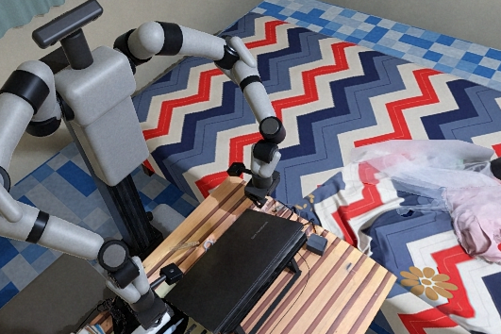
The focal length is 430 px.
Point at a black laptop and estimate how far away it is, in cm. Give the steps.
Position in the image: (202, 298)
Opposite edges: (189, 316), (282, 217)
Size in pixels = √((282 - 189)² + (316 - 217)²) = 136 px
Real size ≈ 34.5 cm
Distance from the camera = focal length · real size / size in pixels = 430 · 34.5 / 136 = 109.1 cm
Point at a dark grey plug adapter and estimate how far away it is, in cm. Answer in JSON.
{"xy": [317, 243], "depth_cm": 115.8}
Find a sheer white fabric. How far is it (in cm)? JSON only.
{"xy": [410, 173], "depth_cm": 157.8}
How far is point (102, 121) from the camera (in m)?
1.155
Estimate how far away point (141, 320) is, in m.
0.950
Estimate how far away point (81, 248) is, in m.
0.856
